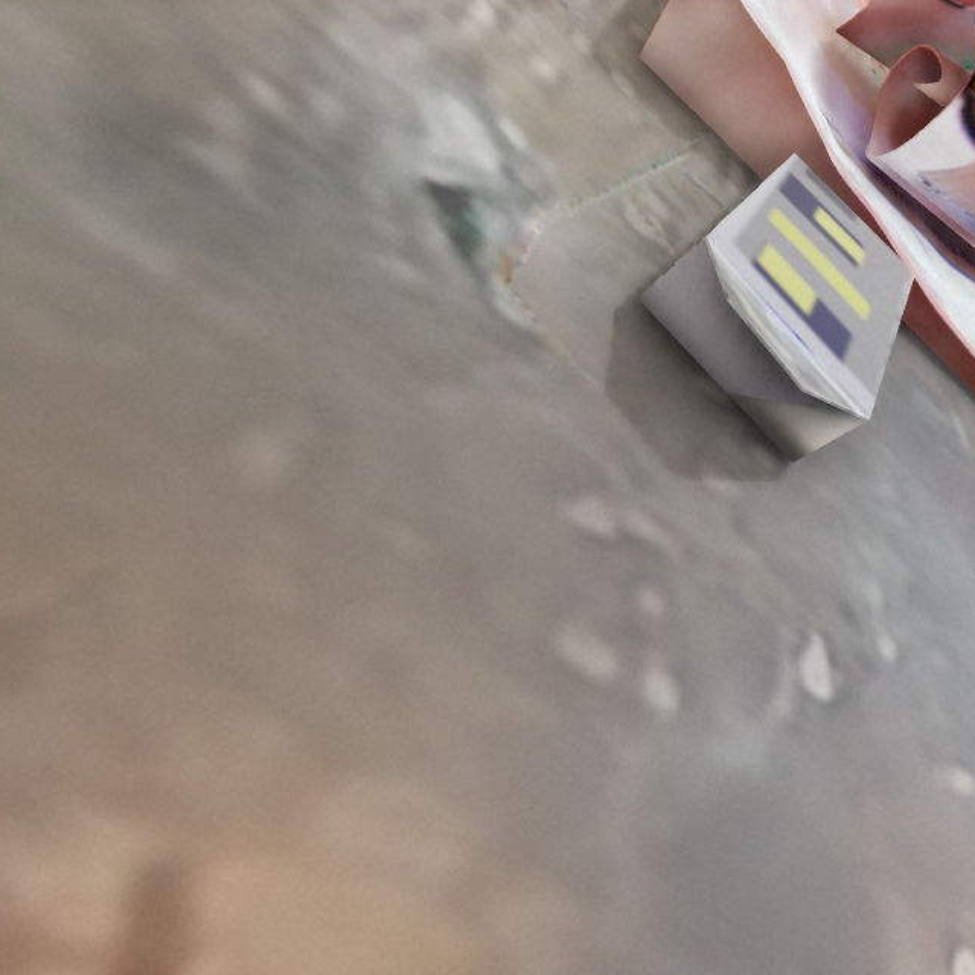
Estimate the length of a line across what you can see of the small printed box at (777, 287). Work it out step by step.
Physical size ≈ 4.9 cm
Opposite edges: (718, 224), (877, 392)
Size in the image = sqrt((877 - 718)^2 + (392 - 224)^2) = 231 px
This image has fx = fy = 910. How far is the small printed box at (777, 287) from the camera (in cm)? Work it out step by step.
Distance from the camera = focal length * physical size / size in the image = 910 * 4.9 / 231 = 19.3 cm
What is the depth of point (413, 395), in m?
0.15
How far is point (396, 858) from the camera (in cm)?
11.7
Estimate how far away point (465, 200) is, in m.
0.17
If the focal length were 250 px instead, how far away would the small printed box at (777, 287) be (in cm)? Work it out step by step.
Distance from the camera = focal length * physical size / size in the image = 250 * 4.9 / 231 = 5.3 cm
